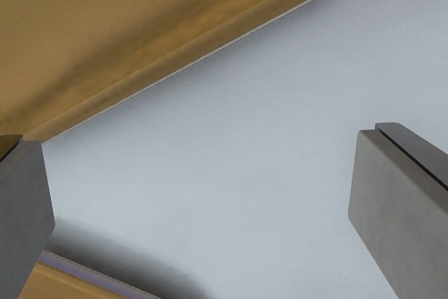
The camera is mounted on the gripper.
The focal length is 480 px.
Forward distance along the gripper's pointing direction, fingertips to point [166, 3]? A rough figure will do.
about 0.07m
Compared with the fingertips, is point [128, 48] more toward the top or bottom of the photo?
top
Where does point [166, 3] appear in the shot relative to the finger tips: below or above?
above
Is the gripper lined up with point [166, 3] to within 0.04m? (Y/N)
Y
